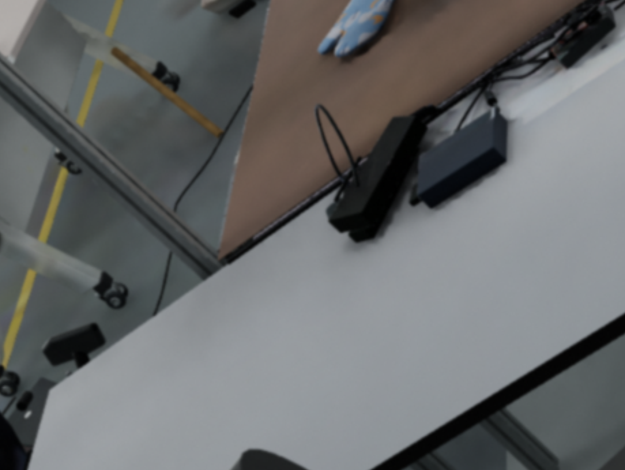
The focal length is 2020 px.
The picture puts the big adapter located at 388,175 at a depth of 3.05 m.
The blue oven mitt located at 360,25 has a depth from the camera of 3.57 m.
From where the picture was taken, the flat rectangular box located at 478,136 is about 2.94 m away.
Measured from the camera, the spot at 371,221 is 3.01 m away.
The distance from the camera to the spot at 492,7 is 3.27 m.
